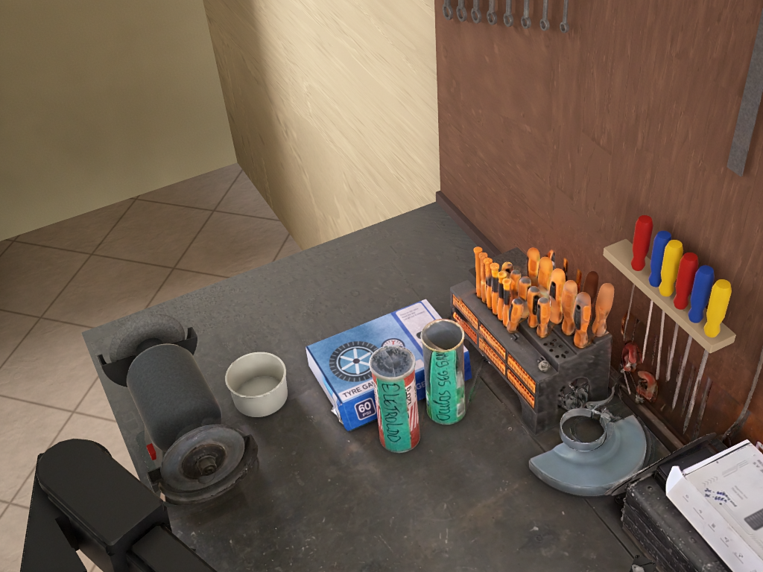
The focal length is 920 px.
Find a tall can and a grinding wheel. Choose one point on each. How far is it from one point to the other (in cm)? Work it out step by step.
Tall can: at (401, 418), depth ~ 143.4 cm
Grinding wheel: at (205, 465), depth ~ 130.9 cm
Gap in the image plane ~ 28.7 cm
Depth gap = 143.4 - 130.9 = 12.5 cm
Straight-line distance = sqrt(gap in the image plane**2 + depth gap**2) = sqrt(28.7**2 + 12.5**2) = 31.3 cm
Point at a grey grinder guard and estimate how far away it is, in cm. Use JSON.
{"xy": [617, 456], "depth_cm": 142.2}
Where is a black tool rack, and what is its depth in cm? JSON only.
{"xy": [584, 369], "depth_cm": 145.0}
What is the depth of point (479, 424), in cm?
152.1
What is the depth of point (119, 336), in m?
1.46
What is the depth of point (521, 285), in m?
1.43
